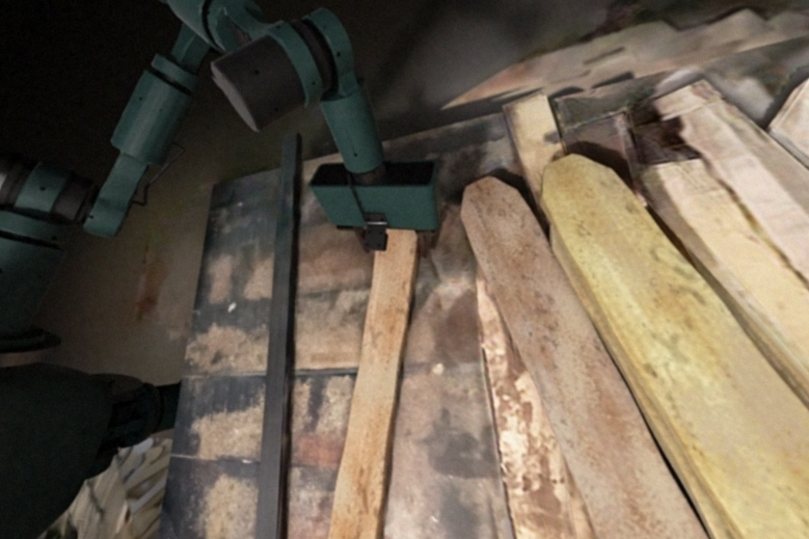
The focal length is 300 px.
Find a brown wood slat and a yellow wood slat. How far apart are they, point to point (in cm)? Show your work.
Brown wood slat: pixel (583, 410), depth ≈ 30.9 cm
Yellow wood slat: pixel (707, 351), depth ≈ 26.2 cm
Gap across the image ≈ 10.8 cm
Depth gap = 30.9 - 26.2 = 4.7 cm
Distance = √(gap across the image² + depth gap²) = √(10.8² + 4.7²) = 11.8 cm
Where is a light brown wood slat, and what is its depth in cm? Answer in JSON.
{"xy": [368, 467], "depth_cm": 39.0}
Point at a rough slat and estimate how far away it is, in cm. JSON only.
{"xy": [713, 156], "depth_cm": 31.6}
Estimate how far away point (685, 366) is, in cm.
26.5
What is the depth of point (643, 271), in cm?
29.9
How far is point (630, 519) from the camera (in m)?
0.271
